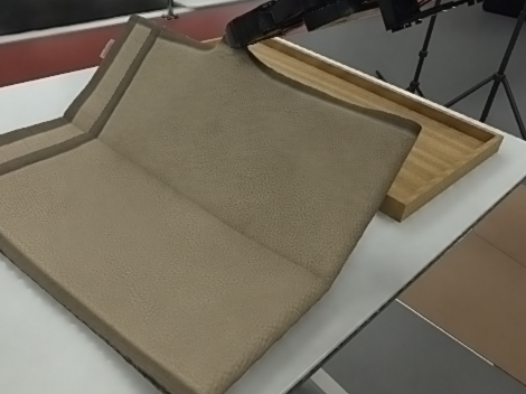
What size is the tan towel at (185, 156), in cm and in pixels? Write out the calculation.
Real size ~ 30.9 cm
Endpoints: (58, 303), (266, 65)
Size in pixels = sqrt((266 - 58)**2 + (303 - 65)**2) = 316 px
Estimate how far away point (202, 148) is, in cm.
53.6
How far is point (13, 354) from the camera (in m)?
0.37
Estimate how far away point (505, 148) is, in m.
0.71
